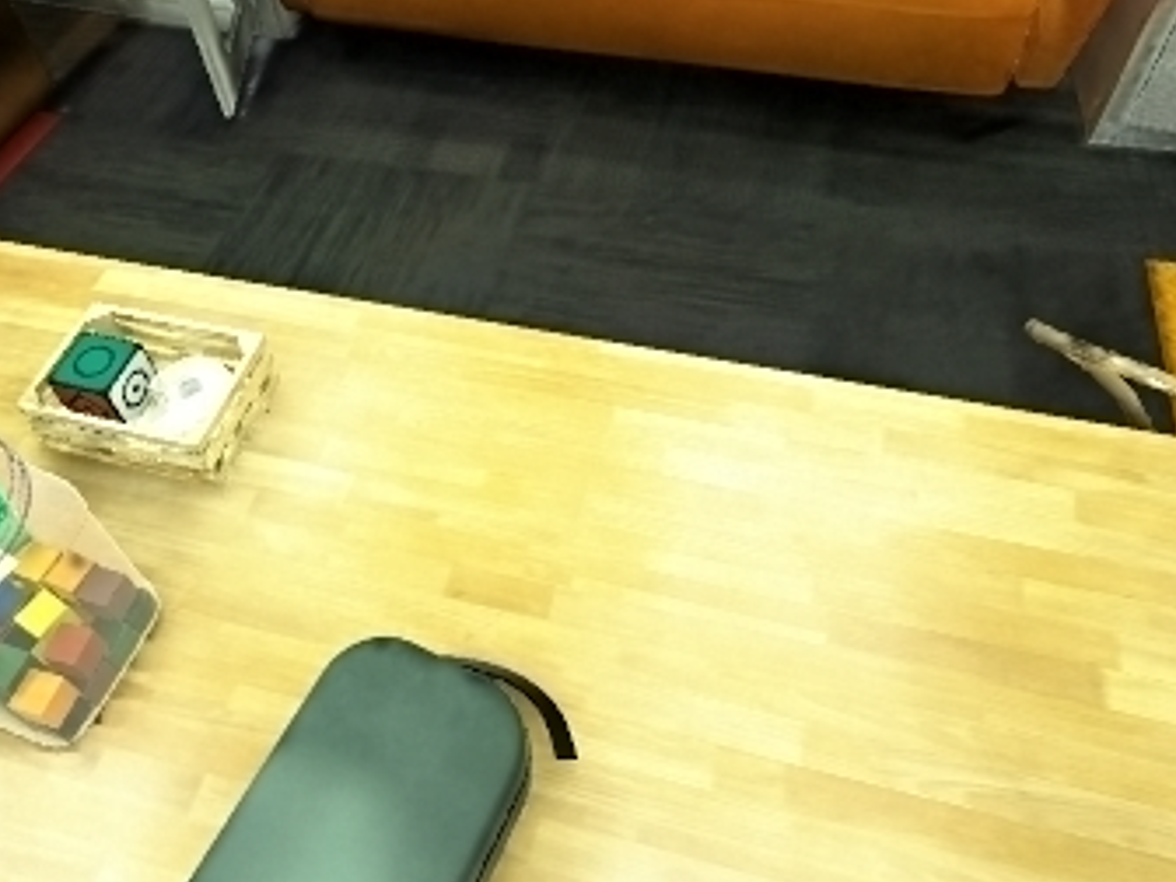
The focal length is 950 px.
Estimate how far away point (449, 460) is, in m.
0.741
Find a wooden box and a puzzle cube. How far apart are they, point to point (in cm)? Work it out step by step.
Wooden box: at (222, 449), depth ~ 72.5 cm
Puzzle cube: at (120, 372), depth ~ 74.4 cm
Gap across the image ~ 10.4 cm
Depth gap = 74.4 - 72.5 = 1.9 cm
Distance = sqrt(gap across the image**2 + depth gap**2) = sqrt(10.4**2 + 1.9**2) = 10.6 cm
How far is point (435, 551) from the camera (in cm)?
69.0
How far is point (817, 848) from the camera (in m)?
0.552
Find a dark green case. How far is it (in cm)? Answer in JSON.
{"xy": [383, 747], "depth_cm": 52.5}
